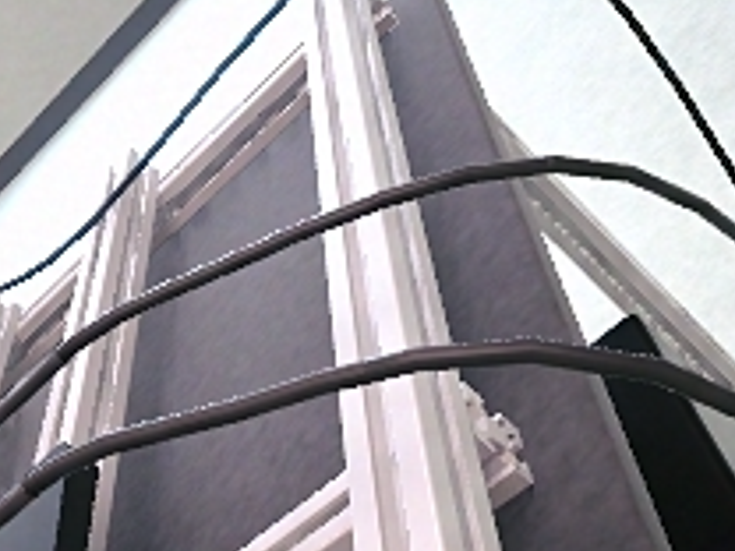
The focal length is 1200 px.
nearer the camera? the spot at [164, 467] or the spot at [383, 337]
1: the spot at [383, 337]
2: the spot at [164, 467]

1: the spot at [383, 337]

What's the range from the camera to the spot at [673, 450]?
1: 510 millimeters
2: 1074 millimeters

1: 510 millimeters

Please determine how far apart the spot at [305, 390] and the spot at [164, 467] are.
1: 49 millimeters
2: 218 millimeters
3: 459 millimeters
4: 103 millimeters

2: 218 millimeters

